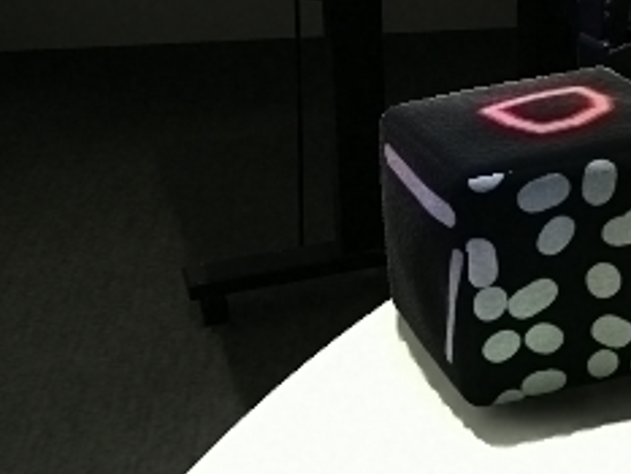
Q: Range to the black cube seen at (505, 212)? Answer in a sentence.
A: In camera coordinates, the black cube seen at (505, 212) has a depth of 311 mm.
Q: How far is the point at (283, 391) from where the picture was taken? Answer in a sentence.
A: In camera coordinates, the point at (283, 391) has a depth of 359 mm.
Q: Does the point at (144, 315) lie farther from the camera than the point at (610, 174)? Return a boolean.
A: true
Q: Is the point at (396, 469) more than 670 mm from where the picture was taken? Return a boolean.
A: false
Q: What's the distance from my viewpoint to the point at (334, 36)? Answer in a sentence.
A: From the lens, the point at (334, 36) is about 1702 mm away.
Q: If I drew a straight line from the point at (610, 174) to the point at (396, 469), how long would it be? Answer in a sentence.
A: distance from the point at (610, 174) to the point at (396, 469) is roughly 100 mm
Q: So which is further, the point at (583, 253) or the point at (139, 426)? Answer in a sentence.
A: Out of the point at (583, 253) and the point at (139, 426), the one further from the camera is the point at (139, 426).
